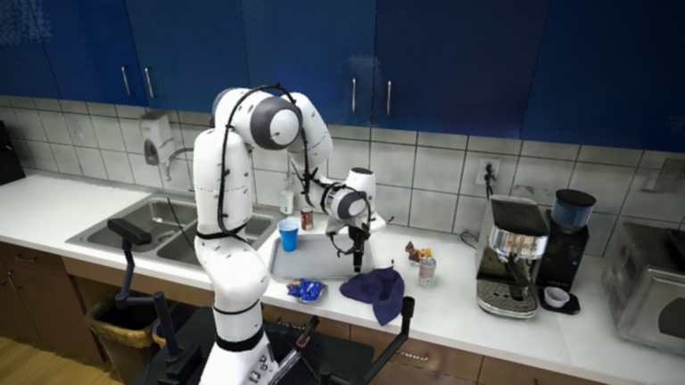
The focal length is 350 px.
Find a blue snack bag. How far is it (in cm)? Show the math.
Pixel: (304, 289)
Endpoints: (288, 290), (323, 290)
Size in the image = 323 - 288 = 35 px
Real size ≈ 11.9 cm
Depth = focal length · real size / size in the image = 350 · 11.9 / 35 = 119.0 cm
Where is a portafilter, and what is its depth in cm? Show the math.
Pixel: (516, 271)
Endpoints: (507, 255), (528, 284)
Size in the image = √((528 - 507)² + (284 - 255)²) = 36 px
Real size ≈ 11.0 cm
Depth = focal length · real size / size in the image = 350 · 11.0 / 36 = 106.9 cm
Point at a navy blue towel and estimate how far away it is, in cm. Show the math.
Pixel: (390, 281)
Endpoints: (366, 303), (398, 271)
Size in the image = √((398 - 366)² + (303 - 271)²) = 45 px
Real size ≈ 15.6 cm
Depth = focal length · real size / size in the image = 350 · 15.6 / 45 = 121.3 cm
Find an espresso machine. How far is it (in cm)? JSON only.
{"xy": [526, 222], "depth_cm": 112.0}
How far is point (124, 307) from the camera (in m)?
0.857
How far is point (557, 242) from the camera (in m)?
1.206
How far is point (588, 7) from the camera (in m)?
0.862
